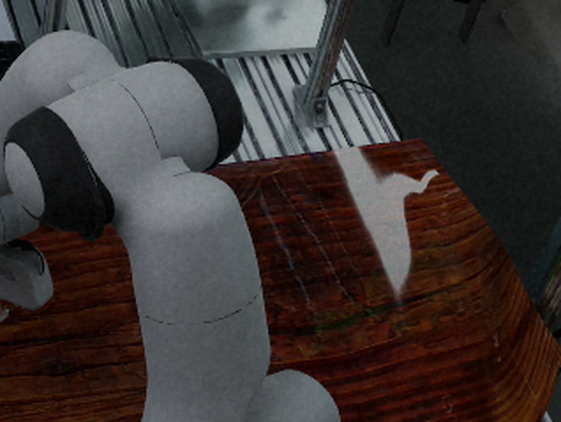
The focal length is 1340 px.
- Which has more distance from the camera: the point at (329, 161) or the point at (217, 361)?
- I think the point at (329, 161).
- Which sits further from the lens, the point at (344, 274) or the point at (231, 124)?
- I'd go with the point at (344, 274).
- Checking: how far is the point at (254, 106) from my camera right now (feet)?
- Roughly 7.2 ft.
- Measure how far the point at (344, 274) and the point at (397, 324) are from each other. In feet, please.
- ~0.4 ft
- What's the as-the-crow-flies distance from the point at (254, 106) to the point at (191, 255) (feet)?
- Roughly 3.6 ft.
